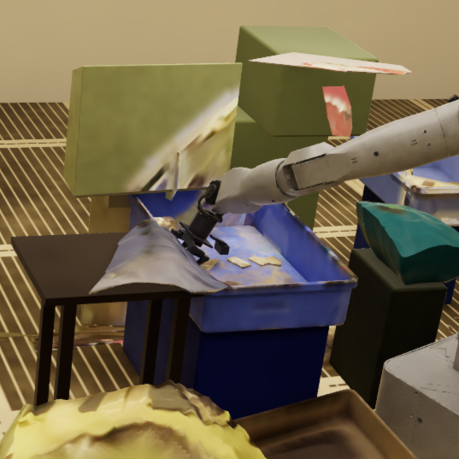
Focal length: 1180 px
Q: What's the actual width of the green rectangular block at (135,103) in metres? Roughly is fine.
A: 0.5 metres.
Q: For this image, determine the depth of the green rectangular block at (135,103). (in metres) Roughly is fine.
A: 3.1 metres.
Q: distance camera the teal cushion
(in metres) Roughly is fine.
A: 3.1 metres.
